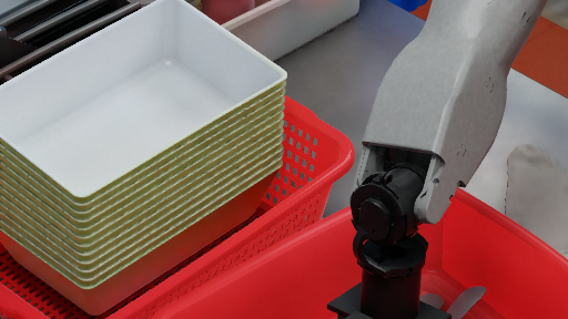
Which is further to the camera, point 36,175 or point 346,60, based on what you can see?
point 346,60

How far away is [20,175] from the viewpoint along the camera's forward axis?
2.139m

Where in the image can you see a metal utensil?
(469, 298)

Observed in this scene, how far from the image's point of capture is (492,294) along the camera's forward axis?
2.216 metres

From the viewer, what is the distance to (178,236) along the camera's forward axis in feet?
7.295

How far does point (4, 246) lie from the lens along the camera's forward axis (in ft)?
7.462

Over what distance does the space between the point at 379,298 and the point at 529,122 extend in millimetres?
579

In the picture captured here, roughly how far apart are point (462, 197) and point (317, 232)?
0.539ft

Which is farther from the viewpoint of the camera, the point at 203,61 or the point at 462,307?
the point at 203,61

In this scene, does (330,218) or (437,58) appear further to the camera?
(330,218)

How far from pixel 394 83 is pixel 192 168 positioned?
308mm

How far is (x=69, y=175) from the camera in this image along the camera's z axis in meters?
2.194

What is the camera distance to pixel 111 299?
7.272 feet

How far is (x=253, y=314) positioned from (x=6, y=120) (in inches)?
13.23

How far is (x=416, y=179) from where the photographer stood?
1935 millimetres

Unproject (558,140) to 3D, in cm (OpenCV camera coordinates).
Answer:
(32.5, -2.3, 245.4)

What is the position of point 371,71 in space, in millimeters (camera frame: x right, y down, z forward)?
(108, -109, 2565)

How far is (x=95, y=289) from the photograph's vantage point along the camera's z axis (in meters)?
2.163
